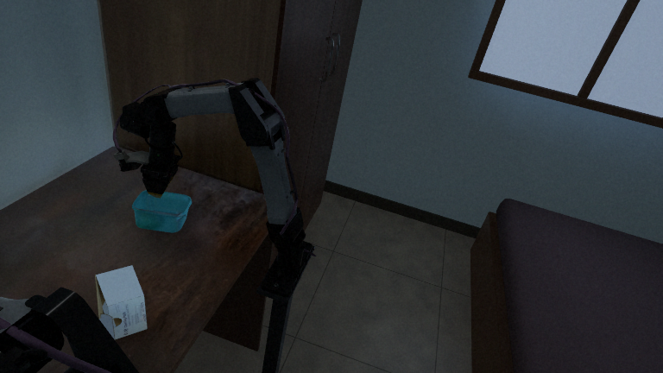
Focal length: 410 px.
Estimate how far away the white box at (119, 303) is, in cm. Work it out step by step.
Actual size ≈ 13.1 cm
Edges: (111, 270), (128, 334)
Size in the image = sqrt((128 - 111)^2 + (334 - 270)^2) = 66 px
Distance from the camera = focal length * actual size / size in the image = 410 * 13.1 / 66 = 81.4 cm
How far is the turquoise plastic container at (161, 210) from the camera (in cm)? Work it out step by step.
Actual size ≈ 13.4 cm
Edges: (132, 207), (187, 214)
Size in the image = sqrt((187 - 132)^2 + (214 - 207)^2) = 55 px
Distance from the camera = focal length * actual size / size in the image = 410 * 13.4 / 55 = 99.9 cm
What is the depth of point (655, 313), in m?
1.629
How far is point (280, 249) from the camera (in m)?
0.980
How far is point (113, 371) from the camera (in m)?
0.347
